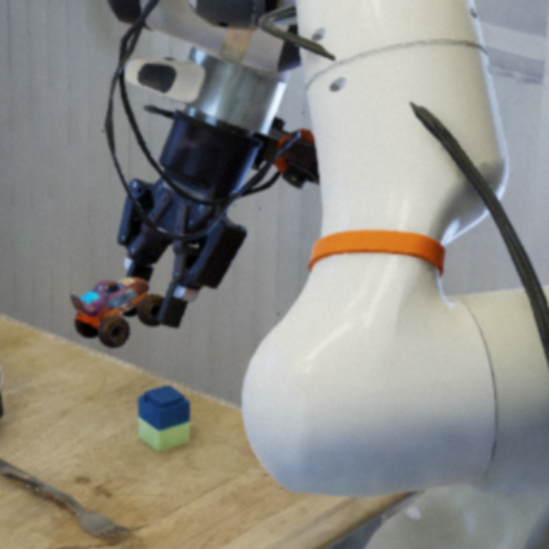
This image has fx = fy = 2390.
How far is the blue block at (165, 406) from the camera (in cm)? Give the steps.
Real size ≈ 4.6 cm
Endpoints: (138, 415), (188, 400)
Size in pixels = √((188 − 138)² + (415 − 400)²) = 52 px
Distance from the camera = focal length × real size / size in pixels = 2390 × 4.6 / 52 = 211.4 cm
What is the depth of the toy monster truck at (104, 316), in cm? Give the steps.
Real size ≈ 7.4 cm
Endpoints: (76, 330), (153, 293)
Size in pixels = √((153 − 76)² + (330 − 293)²) = 85 px
Distance from the camera = focal length × real size / size in pixels = 2390 × 7.4 / 85 = 208.1 cm
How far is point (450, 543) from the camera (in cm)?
140.6
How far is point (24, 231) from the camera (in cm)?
372.0
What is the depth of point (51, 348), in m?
2.21
